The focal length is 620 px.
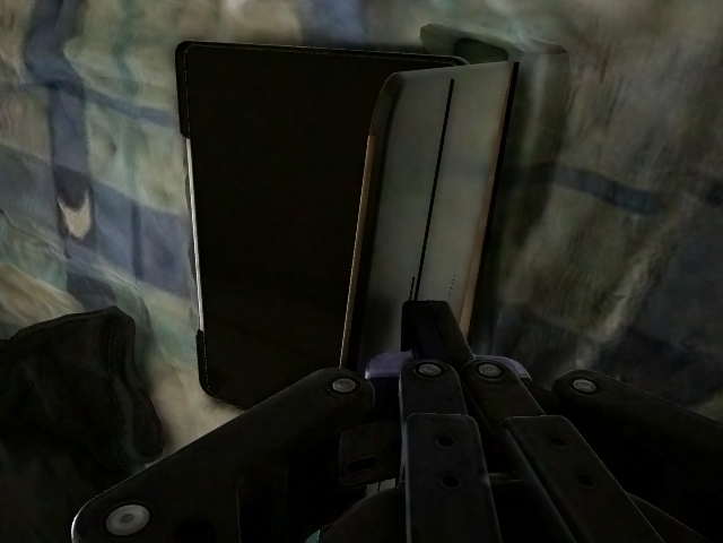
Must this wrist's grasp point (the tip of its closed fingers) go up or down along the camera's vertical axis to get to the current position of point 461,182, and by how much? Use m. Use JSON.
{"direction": "up", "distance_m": 0.052}

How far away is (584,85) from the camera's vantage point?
29.2 centimetres

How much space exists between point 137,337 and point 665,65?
0.515 metres

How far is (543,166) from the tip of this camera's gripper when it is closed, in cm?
17.5

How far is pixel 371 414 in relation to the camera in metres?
0.121

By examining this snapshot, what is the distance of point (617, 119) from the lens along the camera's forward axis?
28.5 centimetres

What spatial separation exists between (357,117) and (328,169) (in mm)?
41

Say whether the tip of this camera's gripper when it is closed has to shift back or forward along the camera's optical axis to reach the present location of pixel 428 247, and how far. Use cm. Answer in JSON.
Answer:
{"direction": "forward", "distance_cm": 2.6}

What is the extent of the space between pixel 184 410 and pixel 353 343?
19.36 inches

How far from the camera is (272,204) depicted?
43.3cm

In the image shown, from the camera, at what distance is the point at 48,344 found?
63.3 cm

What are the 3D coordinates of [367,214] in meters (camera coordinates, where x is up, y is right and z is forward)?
(0.012, 0.001, 0.129)

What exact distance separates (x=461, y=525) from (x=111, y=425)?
0.581m

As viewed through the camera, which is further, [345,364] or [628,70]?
[628,70]

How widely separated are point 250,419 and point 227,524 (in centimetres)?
2.5

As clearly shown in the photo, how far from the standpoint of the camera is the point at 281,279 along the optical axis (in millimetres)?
450

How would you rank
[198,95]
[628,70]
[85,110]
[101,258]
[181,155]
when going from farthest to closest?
[101,258] → [85,110] → [181,155] → [198,95] → [628,70]

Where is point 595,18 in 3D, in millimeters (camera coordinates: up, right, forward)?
(115, 107, 285)

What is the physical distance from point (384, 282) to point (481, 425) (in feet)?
0.153

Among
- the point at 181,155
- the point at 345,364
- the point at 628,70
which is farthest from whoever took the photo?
the point at 181,155

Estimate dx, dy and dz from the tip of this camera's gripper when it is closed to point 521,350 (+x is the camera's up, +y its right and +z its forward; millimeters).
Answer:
(-27, 74, 183)

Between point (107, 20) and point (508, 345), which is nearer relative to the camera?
point (508, 345)

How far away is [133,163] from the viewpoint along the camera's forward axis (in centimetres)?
51.4

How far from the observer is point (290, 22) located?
15.08 inches

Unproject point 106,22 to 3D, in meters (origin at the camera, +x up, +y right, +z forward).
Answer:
(0.193, -0.198, 0.484)

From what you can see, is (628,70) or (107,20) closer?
(628,70)

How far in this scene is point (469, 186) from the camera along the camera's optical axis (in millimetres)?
265
